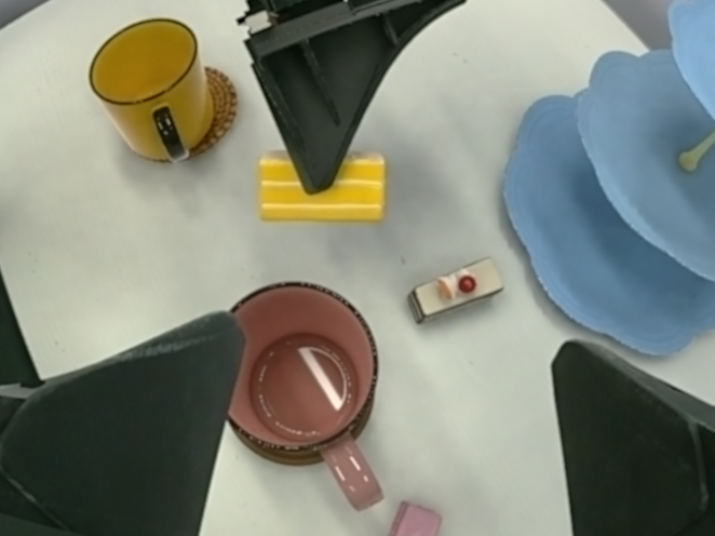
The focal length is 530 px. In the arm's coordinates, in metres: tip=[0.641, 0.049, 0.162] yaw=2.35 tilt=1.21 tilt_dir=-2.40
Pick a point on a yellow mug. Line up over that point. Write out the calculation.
Yellow mug: at (135, 63)
Going straight down, the gripper lands at: (359, 394)
Error right in the image ≈ -0.214 m
Error up in the image ≈ 0.255 m
Image right, in the arm's axes = (cos(yaw), sin(yaw)) = (cos(2.35), sin(2.35)) = (-0.703, 0.711)
Image up, in the arm's axes = (-sin(yaw), cos(yaw)) = (-0.711, -0.703)
Move = error right × image right + error up × image up = -0.214 × (-0.703, 0.711) + 0.255 × (-0.711, -0.703) = (-0.031, -0.331) m
Goal = tip + move = (0.641, 0.049) + (-0.031, -0.331) = (0.610, -0.282) m
Length of the move = √((-0.031)² + (-0.331)²) = 0.332 m
Lined up already (within 0.02 m)? 0.332 ≥ 0.02, so no
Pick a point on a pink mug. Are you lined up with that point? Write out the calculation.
Pink mug: at (300, 380)
Going straight down, the gripper lands at: (359, 394)
Error right in the image ≈ -0.041 m
Error up in the image ≈ 0.008 m
Image right, in the arm's axes = (cos(yaw), sin(yaw)) = (cos(2.35), sin(2.35)) = (-0.703, 0.711)
Image up, in the arm's axes = (-sin(yaw), cos(yaw)) = (-0.711, -0.703)
Move = error right × image right + error up × image up = -0.041 × (-0.703, 0.711) + 0.008 × (-0.711, -0.703) = (0.023, -0.035) m
Goal = tip + move = (0.641, 0.049) + (0.023, -0.035) = (0.664, 0.014) m
Length of the move = √(0.023² + (-0.035)²) = 0.042 m
Lined up (within 0.02 m)? 0.042 ≥ 0.02, so no
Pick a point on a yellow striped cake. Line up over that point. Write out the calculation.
Yellow striped cake: at (281, 181)
Going straight down, the gripper lands at: (359, 394)
Error right in the image ≈ -0.051 m
Error up in the image ≈ 0.092 m
Image right, in the arm's axes = (cos(yaw), sin(yaw)) = (cos(2.35), sin(2.35)) = (-0.703, 0.711)
Image up, in the arm's axes = (-sin(yaw), cos(yaw)) = (-0.711, -0.703)
Move = error right × image right + error up × image up = -0.051 × (-0.703, 0.711) + 0.092 × (-0.711, -0.703) = (-0.030, -0.101) m
Goal = tip + move = (0.641, 0.049) + (-0.030, -0.101) = (0.611, -0.052) m
Length of the move = √((-0.030)² + (-0.101)²) = 0.105 m
Lined up already (within 0.02 m)? 0.105 ≥ 0.02, so no
